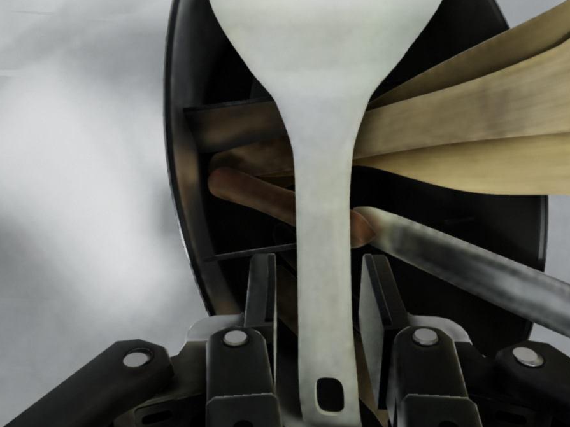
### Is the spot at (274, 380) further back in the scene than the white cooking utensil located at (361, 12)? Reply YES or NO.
NO

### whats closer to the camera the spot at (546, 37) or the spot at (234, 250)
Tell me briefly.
The nearer one is the spot at (546, 37).

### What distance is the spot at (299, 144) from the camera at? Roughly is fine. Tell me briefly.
That's 0.22 meters.

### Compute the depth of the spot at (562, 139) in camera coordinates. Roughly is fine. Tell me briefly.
The camera is 0.18 meters from the spot at (562, 139).

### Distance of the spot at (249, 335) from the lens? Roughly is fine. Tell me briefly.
I'd estimate 0.13 meters.

